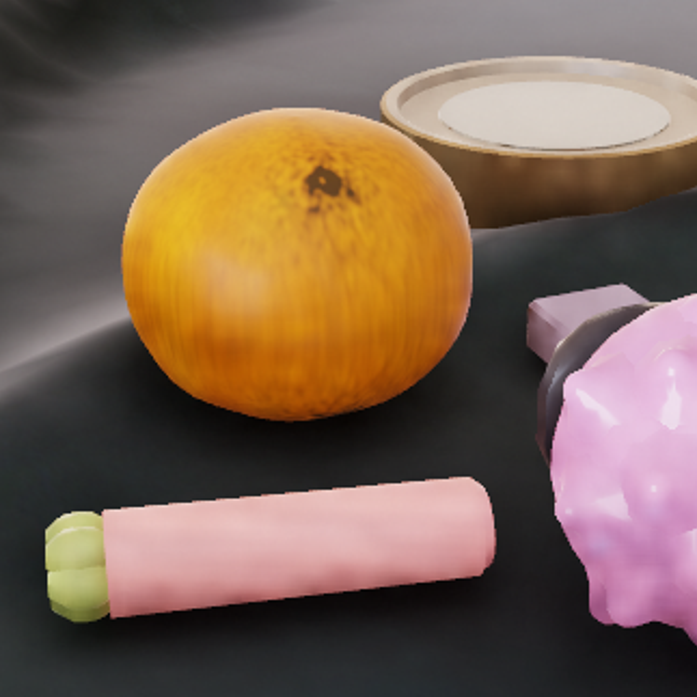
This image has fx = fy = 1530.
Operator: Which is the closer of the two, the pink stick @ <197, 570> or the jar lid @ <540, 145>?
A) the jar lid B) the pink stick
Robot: B)
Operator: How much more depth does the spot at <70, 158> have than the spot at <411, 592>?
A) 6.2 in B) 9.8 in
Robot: A)
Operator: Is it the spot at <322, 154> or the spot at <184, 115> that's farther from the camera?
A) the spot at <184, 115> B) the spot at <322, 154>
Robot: A)
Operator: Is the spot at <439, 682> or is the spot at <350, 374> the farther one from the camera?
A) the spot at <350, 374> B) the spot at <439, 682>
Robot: A)
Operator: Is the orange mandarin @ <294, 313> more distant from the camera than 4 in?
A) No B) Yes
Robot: B)
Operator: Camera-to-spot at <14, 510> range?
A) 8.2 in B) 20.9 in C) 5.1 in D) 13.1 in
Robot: A)
